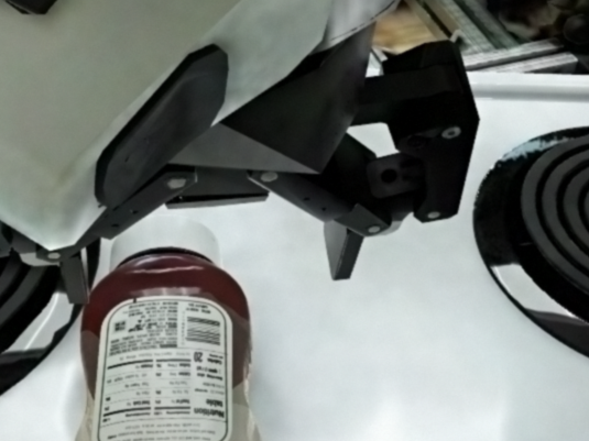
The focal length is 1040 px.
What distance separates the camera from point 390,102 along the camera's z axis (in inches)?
11.18

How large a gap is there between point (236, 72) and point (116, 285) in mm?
278

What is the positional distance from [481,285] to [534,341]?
0.133 ft

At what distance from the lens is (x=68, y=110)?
159mm

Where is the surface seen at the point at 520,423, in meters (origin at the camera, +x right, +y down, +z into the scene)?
(0.099, 0.089, 0.466)

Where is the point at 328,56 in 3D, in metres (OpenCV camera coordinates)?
(0.008, -0.037, 0.233)

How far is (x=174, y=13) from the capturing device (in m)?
0.16

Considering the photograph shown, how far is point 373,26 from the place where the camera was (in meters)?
0.24

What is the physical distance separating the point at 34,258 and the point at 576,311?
327mm

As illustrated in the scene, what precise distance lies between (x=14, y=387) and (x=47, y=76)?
1.080 feet

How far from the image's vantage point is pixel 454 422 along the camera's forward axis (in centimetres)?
46.5

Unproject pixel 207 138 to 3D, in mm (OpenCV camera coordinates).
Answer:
(-19, -18, 231)

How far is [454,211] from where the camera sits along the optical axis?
0.33m

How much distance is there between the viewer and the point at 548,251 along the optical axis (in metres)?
0.53

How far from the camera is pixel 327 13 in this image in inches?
7.27

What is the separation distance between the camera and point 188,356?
41.7 cm

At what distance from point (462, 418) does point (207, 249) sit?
136 millimetres

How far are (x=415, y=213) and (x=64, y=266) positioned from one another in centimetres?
11.1
